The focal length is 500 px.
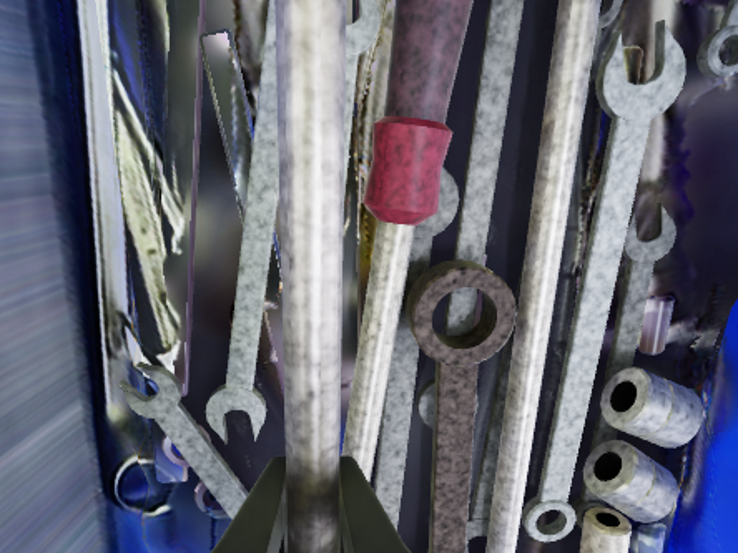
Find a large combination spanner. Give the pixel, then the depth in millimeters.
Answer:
(595, 306), 196 millimeters

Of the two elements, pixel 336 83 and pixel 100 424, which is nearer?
pixel 336 83

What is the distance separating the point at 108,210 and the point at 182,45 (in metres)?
0.065

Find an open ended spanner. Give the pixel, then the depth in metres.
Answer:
[155,407], 0.187 metres

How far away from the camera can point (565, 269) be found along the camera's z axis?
201 mm

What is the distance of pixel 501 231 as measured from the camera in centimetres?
19.5

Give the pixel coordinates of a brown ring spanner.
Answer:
(457,425)

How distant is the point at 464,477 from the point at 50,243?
0.606 feet

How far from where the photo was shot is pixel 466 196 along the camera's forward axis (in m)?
0.187

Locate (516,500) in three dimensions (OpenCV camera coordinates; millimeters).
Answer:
(60, 93, 205)

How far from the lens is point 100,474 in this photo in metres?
0.210

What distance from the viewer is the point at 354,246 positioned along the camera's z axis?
0.187m

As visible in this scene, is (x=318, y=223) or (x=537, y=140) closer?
(x=318, y=223)

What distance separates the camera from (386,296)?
0.173 m

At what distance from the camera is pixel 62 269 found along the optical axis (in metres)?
0.185

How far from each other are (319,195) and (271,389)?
0.141 meters

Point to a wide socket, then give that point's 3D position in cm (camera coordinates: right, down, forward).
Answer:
[657,487], at (11.0, 8.2, 19.7)

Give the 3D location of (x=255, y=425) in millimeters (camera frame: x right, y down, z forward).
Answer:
(-46, 60, 193)

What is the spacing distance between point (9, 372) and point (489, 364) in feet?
0.571

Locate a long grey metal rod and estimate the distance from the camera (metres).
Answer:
(305, 82), 0.072 metres

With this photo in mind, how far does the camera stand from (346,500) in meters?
0.081
